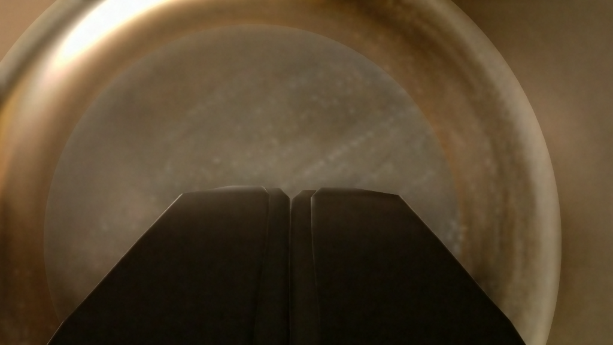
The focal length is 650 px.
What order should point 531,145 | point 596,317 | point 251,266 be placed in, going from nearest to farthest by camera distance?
point 251,266 < point 596,317 < point 531,145

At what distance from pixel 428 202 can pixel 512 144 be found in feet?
0.057

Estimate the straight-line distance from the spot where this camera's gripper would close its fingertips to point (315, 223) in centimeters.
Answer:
1.8

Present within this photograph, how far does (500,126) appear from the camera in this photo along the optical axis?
0.112 meters

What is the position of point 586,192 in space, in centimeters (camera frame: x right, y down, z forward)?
(4.0, 0.3, 9.3)

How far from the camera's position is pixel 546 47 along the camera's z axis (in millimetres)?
91

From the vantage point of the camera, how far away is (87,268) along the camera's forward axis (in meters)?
0.124

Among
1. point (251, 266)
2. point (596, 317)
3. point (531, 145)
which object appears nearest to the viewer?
point (251, 266)

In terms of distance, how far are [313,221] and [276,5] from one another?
6.9 cm

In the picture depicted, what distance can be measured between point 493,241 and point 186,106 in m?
0.061

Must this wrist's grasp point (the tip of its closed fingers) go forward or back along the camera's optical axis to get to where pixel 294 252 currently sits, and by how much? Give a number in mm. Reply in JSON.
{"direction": "back", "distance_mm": 23}

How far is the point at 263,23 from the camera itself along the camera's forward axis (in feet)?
0.404

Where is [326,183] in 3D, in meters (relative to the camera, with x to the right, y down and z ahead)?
(0.004, 0.002, 0.119)

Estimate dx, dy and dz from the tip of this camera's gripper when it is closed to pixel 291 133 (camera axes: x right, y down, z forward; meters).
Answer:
(-0.001, -0.017, 0.039)

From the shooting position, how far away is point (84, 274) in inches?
4.87

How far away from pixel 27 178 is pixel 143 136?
0.024 metres

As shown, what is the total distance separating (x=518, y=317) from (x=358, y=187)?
0.035 meters

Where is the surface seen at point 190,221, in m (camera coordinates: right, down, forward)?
(-0.011, 0.005, 0.064)

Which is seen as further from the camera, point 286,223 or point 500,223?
point 500,223

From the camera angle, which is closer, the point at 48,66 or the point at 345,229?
the point at 345,229

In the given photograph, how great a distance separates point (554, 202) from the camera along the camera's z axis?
105mm

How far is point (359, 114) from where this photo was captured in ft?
0.391

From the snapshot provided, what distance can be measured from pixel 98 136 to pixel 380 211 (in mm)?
76

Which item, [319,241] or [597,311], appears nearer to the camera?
[319,241]

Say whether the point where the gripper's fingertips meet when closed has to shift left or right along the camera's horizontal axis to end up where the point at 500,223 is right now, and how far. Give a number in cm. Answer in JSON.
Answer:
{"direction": "right", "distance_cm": 3.5}

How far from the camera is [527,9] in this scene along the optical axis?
0.091 m

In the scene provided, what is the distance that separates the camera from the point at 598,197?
89 mm
